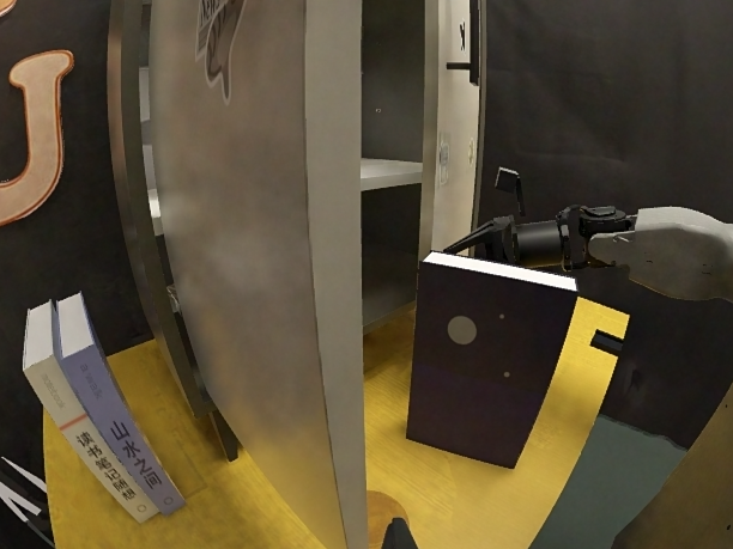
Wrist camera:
Query: How deep is the blue-purple book seen at (x=113, y=427) relative to the fingertips, in the gripper's pointing direction? Reply in plain English.
Result: For the fingertips to be even with the blue-purple book seen at (x=113, y=427), the arm must advance 135 millimetres.
Query: Which way is the book seen at (x=496, y=400) from the fingertips, left or right, and how far? Reply in plain English.
Result: The side offset from the fingertips to the book seen at (x=496, y=400) works out to 130 millimetres right.
Query: How far away does the book seen at (x=496, y=400) sit from the point where this was shot? Reply in plain English.
Result: The book seen at (x=496, y=400) lies at roughly 366 millimetres from the camera.
